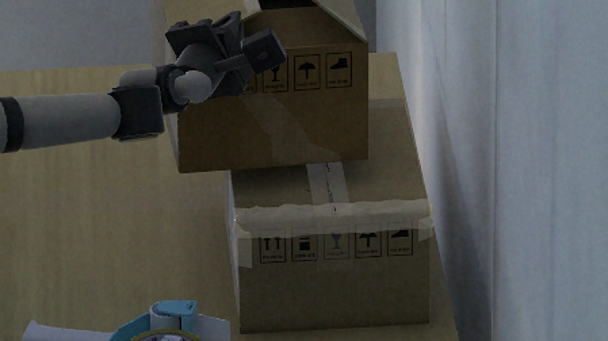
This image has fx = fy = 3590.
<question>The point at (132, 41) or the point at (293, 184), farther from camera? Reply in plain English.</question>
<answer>Depth comparison of the point at (132, 41) and the point at (293, 184): the farther is the point at (132, 41).</answer>
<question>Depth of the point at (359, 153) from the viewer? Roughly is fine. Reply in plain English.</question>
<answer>Measured from the camera, the point at (359, 153) is 444 cm away.</answer>
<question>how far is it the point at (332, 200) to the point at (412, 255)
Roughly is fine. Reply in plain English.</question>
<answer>The estimated distance from the point at (412, 255) to the point at (332, 200) is 12 cm.</answer>
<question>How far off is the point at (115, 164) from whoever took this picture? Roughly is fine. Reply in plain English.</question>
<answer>The distance from the camera to the point at (115, 164) comes out to 485 cm.</answer>
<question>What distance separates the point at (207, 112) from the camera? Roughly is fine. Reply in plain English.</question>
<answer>Along the camera's viewing axis, the point at (207, 112) is 438 cm out.</answer>
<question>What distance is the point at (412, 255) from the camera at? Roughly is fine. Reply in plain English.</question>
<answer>The camera sees the point at (412, 255) at a depth of 442 cm.</answer>
